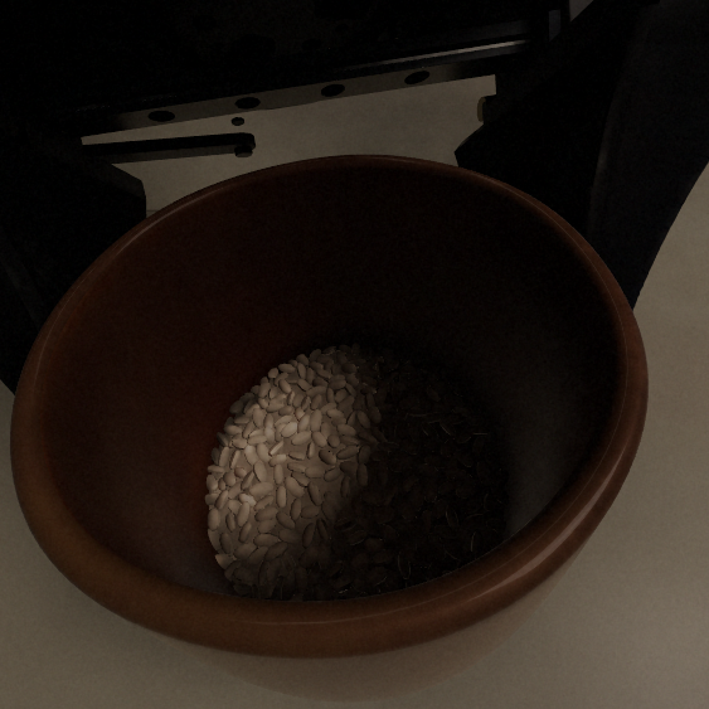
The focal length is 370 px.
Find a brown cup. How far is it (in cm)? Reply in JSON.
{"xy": [311, 418], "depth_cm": 8.3}
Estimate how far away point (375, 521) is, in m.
0.069
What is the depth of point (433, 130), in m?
0.275
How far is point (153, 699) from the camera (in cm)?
8.6
